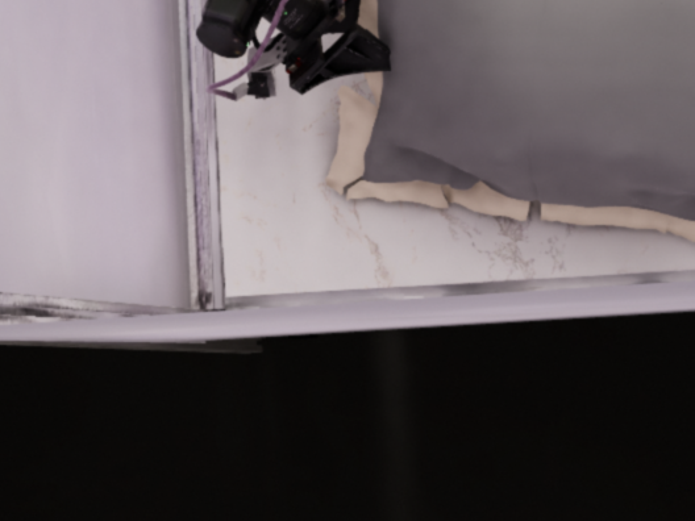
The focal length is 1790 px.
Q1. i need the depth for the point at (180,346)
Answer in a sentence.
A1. The distance from the camera to the point at (180,346) is 7.8 feet.

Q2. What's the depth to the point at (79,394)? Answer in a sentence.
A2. Along the camera's viewing axis, the point at (79,394) is 9.8 feet out.

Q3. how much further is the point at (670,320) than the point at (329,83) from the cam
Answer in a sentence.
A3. The depth of the point at (670,320) minus the depth of the point at (329,83) comes out to 2.2 feet.

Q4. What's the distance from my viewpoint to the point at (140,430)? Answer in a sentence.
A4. From the viewpoint of this photo, the point at (140,430) is 9.7 feet away.

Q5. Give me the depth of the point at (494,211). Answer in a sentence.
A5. The point at (494,211) sits 6.9 feet from the camera.

